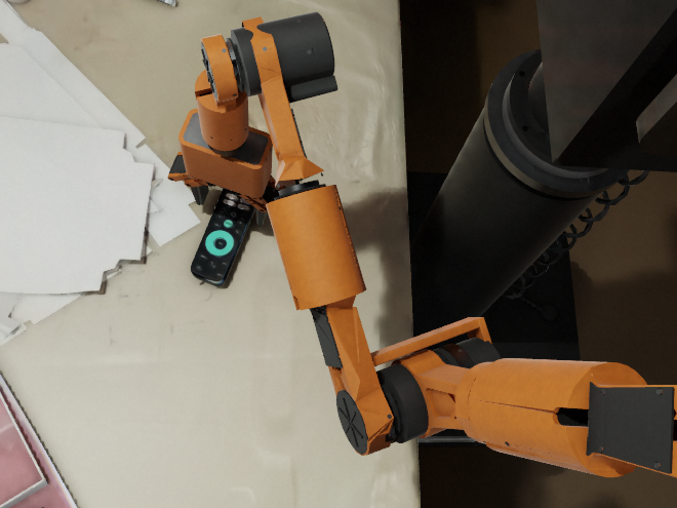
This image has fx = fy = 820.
### Can you tell how far the point at (484,333) is from the camera? Reply in plain English.
70.7 cm from the camera.

### Can you tell how far the point at (442,259) is from the camera? Reply in plain English.
106.6 cm from the camera.

### Can you tell how far the point at (464,96) is from the camera? Reply in plain English.
200.3 cm from the camera.

